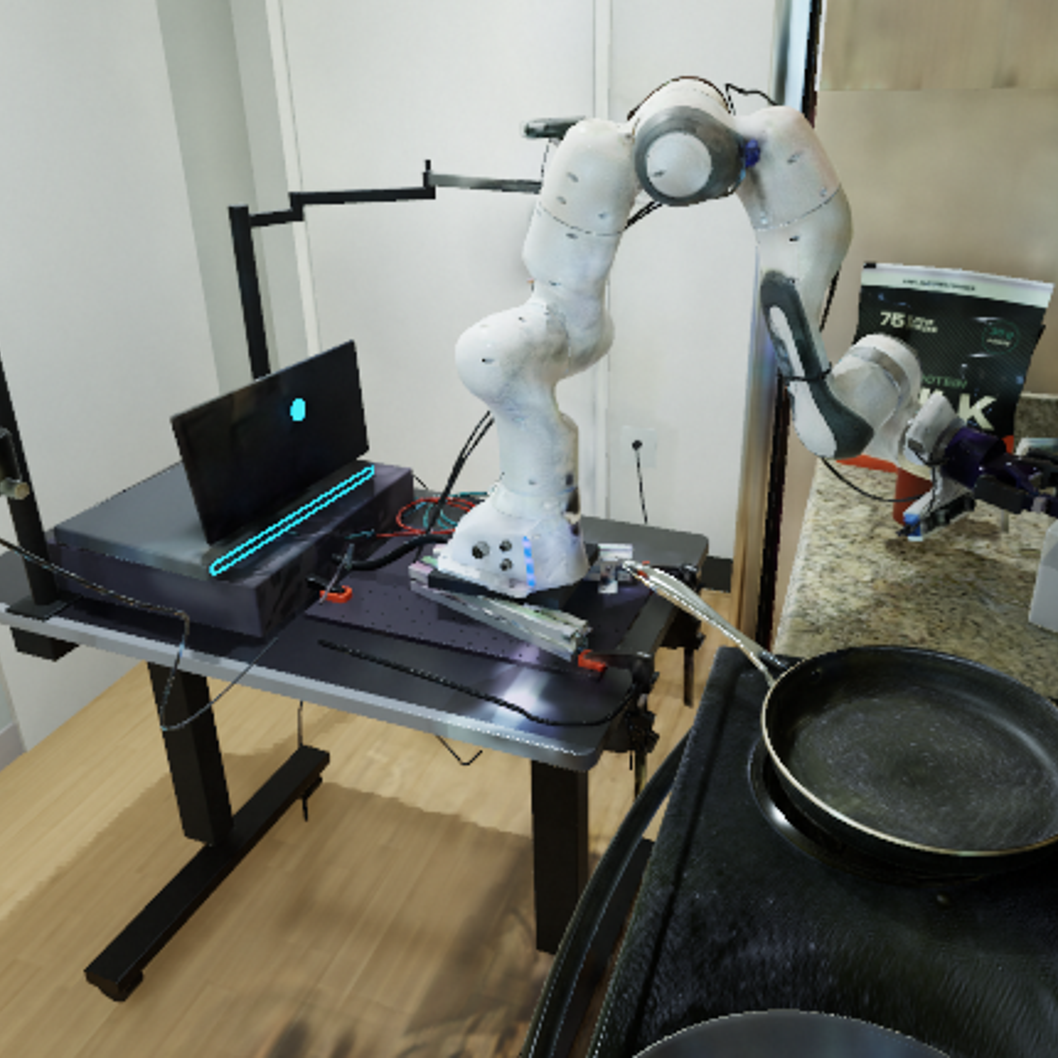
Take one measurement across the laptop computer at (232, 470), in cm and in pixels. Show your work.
Actual span ≈ 45.5 cm
Edge pixels: (104, 553), (361, 389)
Span in pixels = √((361 - 104)² + (553 - 389)²) = 305 px
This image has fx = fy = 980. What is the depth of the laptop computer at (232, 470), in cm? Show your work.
Depth = focal length · actual span / span in pixels = 980 · 45.5 / 305 = 146.2 cm
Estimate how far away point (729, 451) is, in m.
2.862
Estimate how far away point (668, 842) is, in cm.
79.1
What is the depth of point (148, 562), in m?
1.385
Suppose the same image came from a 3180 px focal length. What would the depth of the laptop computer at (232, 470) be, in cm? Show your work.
Depth = focal length · actual span / span in pixels = 3180 · 45.5 / 305 = 474.4 cm
